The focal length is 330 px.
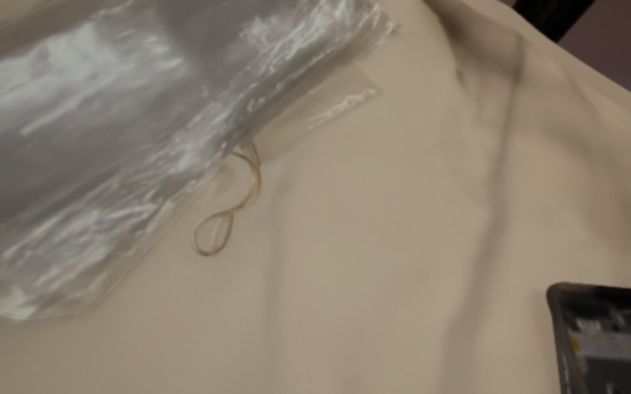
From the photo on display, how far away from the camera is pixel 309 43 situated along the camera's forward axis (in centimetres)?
19.4

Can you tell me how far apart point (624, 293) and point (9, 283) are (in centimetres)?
23.5

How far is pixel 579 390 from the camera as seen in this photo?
4.70 inches

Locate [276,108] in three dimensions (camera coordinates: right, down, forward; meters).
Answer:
(-0.020, -0.045, 0.169)

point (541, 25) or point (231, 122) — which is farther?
point (541, 25)

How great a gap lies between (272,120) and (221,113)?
25 millimetres

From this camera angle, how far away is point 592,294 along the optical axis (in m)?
0.140

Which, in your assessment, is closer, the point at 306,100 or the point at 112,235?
the point at 112,235

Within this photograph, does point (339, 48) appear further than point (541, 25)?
No

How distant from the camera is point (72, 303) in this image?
107mm

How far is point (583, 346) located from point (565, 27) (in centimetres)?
64.1

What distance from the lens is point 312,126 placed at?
6.68 inches

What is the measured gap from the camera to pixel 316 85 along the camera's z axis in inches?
7.25

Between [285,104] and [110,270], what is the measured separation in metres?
0.109

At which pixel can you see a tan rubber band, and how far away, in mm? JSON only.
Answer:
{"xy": [194, 232], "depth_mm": 128}

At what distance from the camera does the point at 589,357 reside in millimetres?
126

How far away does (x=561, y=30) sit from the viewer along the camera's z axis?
56.7 cm

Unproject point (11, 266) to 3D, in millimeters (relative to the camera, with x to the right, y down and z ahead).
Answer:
(-97, 22, 106)
